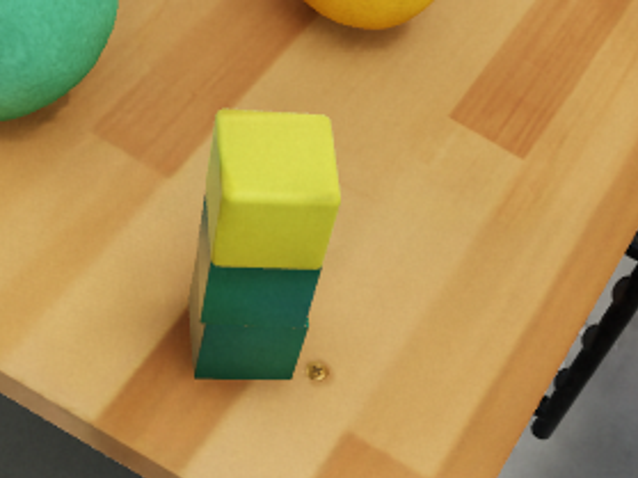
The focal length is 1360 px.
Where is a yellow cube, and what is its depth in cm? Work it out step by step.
Position in the image: (282, 158)
Opposite edges: (273, 112), (273, 267)
Size in the image = 267 − 112 = 155 px
True size ≈ 3.9 cm
Distance from the camera = focal length × true size ÷ size in the image = 1360 × 3.9 ÷ 155 = 34.2 cm
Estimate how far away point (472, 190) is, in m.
0.463
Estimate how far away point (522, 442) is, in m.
1.119
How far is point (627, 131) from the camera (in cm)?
49.7
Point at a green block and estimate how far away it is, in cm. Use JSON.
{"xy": [275, 362], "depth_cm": 39.4}
